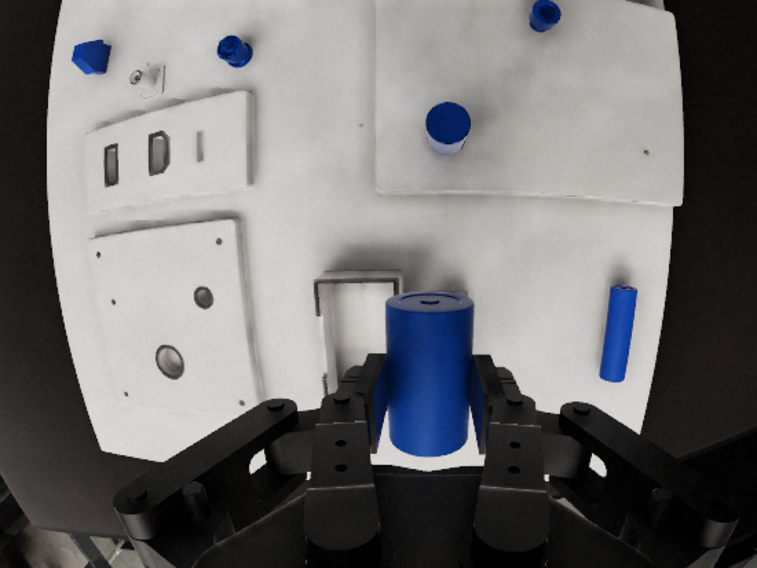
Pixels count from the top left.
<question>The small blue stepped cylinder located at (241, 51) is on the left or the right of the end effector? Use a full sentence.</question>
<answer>With the gripper as reference, the small blue stepped cylinder located at (241, 51) sits to the left.</answer>
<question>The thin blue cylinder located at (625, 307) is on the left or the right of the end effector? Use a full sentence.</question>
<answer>With the gripper as reference, the thin blue cylinder located at (625, 307) sits to the right.</answer>
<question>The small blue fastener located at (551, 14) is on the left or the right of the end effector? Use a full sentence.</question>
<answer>With the gripper as reference, the small blue fastener located at (551, 14) sits to the right.</answer>
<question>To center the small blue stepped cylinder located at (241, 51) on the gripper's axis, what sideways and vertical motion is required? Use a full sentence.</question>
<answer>In the end effector's frame, pointing the fingers straight at the small blue stepped cylinder located at (241, 51) calls for a shift of 91 millimetres to the left and 147 millimetres up.</answer>
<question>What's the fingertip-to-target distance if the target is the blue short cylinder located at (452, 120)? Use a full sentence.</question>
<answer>The blue short cylinder located at (452, 120) lies roughly 97 millimetres from the fingertips.</answer>
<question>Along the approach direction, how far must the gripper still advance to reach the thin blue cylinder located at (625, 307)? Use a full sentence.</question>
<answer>Depth-wise, along the approach, the thin blue cylinder located at (625, 307) lies in front of the fingers by 43 millimetres.</answer>
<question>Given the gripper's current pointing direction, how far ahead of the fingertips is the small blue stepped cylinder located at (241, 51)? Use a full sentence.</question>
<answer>The gripper's remaining advance to be level with the small blue stepped cylinder located at (241, 51) is 47 millimetres.</answer>
